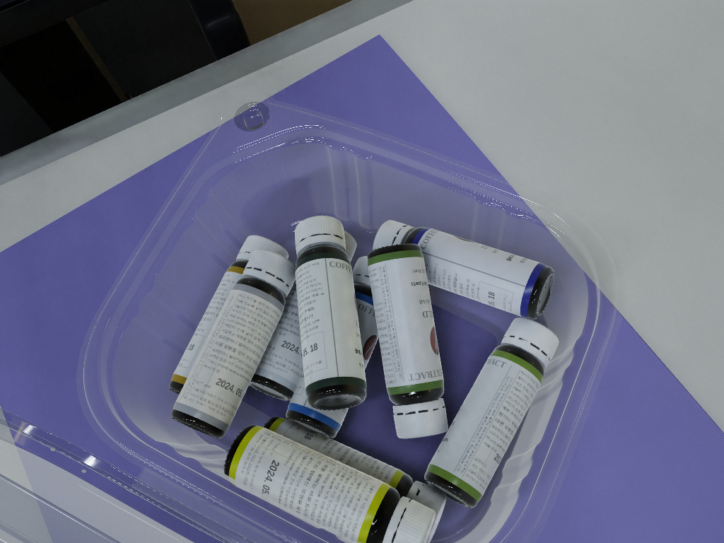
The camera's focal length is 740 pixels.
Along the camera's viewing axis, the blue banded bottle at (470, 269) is 306 mm out.
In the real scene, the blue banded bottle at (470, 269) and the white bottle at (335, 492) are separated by 106 mm, point to point.
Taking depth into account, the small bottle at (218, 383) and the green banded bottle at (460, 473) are 99 mm apart.
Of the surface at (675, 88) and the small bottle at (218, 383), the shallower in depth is the small bottle at (218, 383).
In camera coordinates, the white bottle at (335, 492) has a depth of 260 mm.
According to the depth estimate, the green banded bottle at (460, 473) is 278 mm from the camera.
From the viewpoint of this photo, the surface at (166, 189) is 380 mm away.
